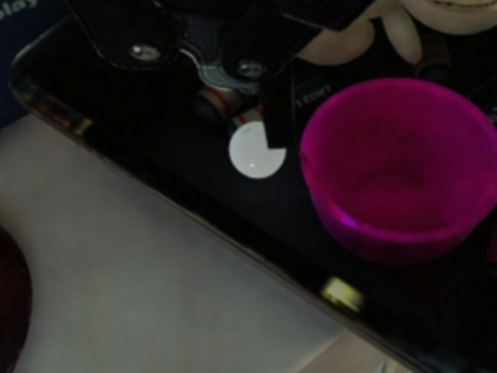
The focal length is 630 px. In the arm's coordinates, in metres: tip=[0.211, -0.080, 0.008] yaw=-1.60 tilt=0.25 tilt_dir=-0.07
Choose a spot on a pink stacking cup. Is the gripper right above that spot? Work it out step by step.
Pink stacking cup: at (422, 164)
Going straight down, the gripper lands at: (402, 213)
Error right in the picture: about 0.009 m
Error up in the picture: about 0.016 m
Picture right, in the arm's axes = (cos(yaw), sin(yaw)) = (cos(-1.60), sin(-1.60)) = (-0.029, -1.000)
Picture up, in the arm's axes = (-sin(yaw), cos(yaw)) = (1.000, -0.029)
Move = error right * picture right + error up * picture up = 0.009 * (-0.029, -1.000) + 0.016 * (1.000, -0.029) = (0.016, -0.009) m
New position = tip + move = (0.211, -0.080) + (0.016, -0.009) = (0.227, -0.089) m
Length of the move = sqrt(0.016^2 + (-0.009)^2) = 0.018 m
Lined up (within 0.02 m)? 0.018 < 0.02, so yes
